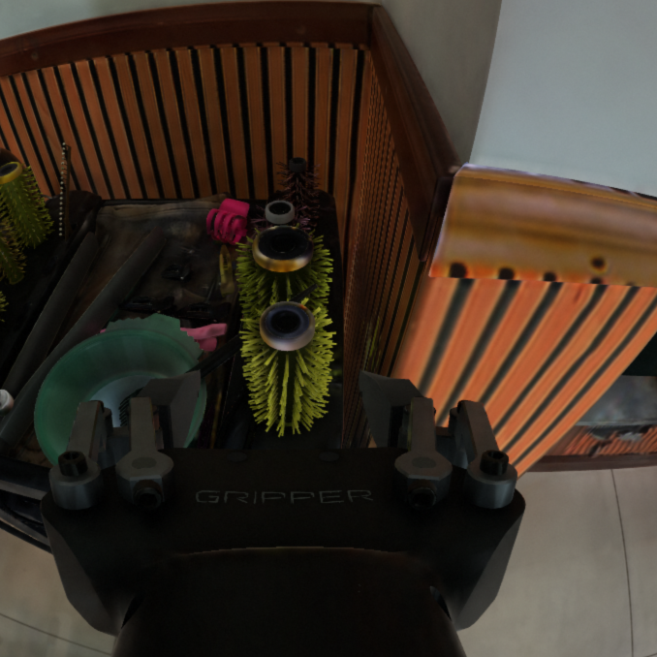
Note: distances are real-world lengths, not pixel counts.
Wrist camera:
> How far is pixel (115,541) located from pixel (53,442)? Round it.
26 cm
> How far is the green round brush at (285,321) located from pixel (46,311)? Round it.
26 cm
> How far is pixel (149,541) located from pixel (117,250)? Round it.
47 cm
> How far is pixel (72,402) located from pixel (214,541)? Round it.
31 cm
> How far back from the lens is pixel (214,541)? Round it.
7 cm
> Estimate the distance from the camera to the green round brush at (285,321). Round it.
25 cm
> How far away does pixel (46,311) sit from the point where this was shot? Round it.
37 cm
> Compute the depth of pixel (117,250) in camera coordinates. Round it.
47 cm
